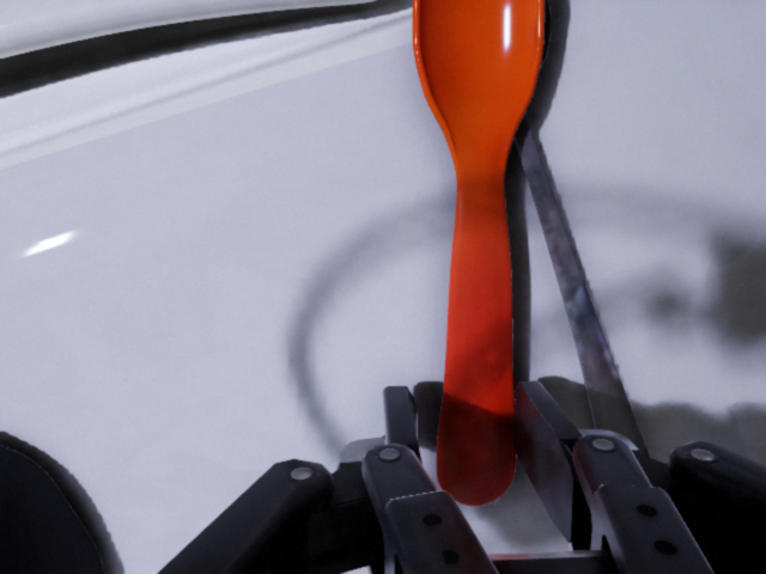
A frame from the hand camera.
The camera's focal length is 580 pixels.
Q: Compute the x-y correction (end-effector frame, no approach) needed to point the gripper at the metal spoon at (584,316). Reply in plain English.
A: Slide 3.8 centimeters right and 2.8 centimeters up.
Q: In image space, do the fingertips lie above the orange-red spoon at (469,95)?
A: No.
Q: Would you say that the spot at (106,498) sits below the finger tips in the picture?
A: Yes.
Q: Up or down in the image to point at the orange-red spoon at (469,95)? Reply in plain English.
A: Up, as the camera sees it.
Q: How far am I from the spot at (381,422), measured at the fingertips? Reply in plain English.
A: 2.6 centimeters from the fingertips.
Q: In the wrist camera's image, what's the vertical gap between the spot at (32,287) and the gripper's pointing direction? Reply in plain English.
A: Shift 3.7 centimeters up to line up.
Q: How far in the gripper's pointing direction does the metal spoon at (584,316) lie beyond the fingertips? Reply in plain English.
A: 0.7 centimeters along the approach axis.
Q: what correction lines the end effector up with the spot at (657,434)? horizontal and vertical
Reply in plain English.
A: 6.5 centimeters right and 1.2 centimeters down in the tool frame.
